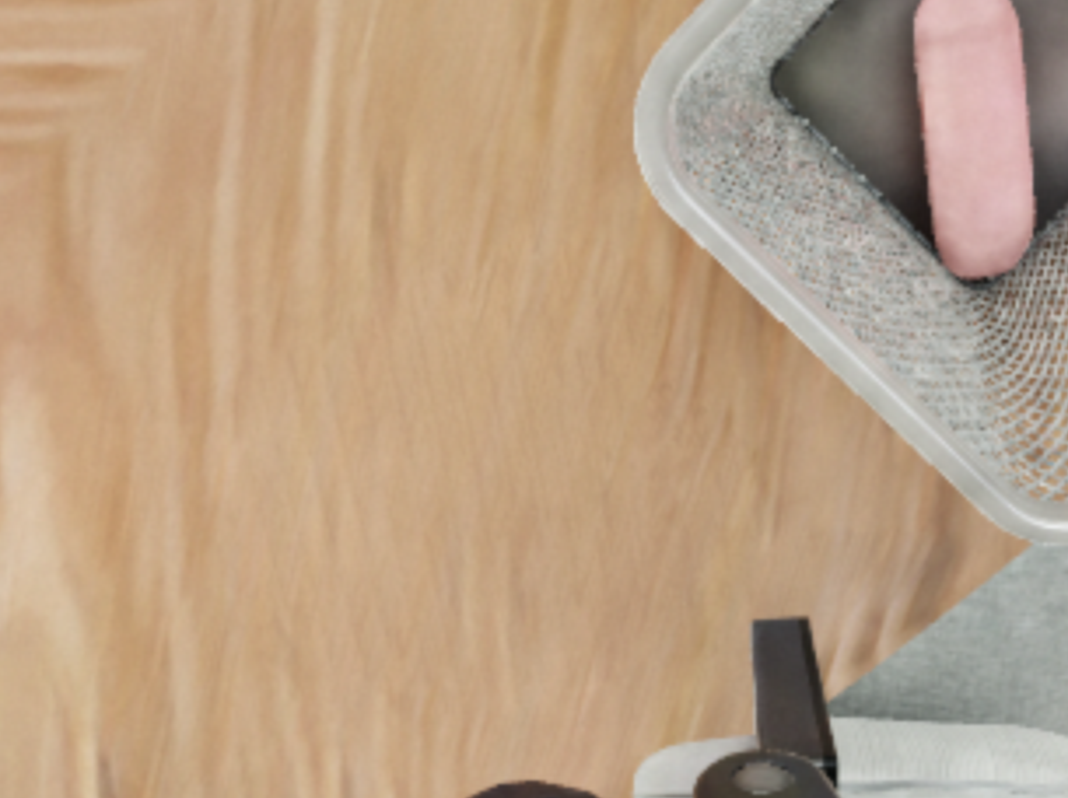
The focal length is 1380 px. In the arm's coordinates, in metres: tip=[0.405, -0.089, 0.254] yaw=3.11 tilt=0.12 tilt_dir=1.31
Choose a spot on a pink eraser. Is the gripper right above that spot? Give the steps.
Pink eraser: pixel (961, 22)
Going straight down, the gripper lands at: (852, 332)
Offset right in the picture ≈ 0.020 m
Offset up in the picture ≈ 0.067 m
Picture right, in the arm's axes = (cos(yaw), sin(yaw)) = (cos(3.11), sin(3.11)) = (-1.000, 0.032)
Picture up, in the arm's axes = (-sin(yaw), cos(yaw)) = (-0.032, -1.000)
Move = offset right × picture right + offset up × picture up = 0.020 × (-1.000, 0.032) + 0.067 × (-0.032, -1.000) = (-0.022, -0.066) m
New position = tip + move = (0.405, -0.089) + (-0.022, -0.066) = (0.383, -0.155) m
Distance to move = √((-0.022)² + (-0.066)²) = 0.070 m
Lined up (within 0.02 m)? 0.070 ≥ 0.02, so no
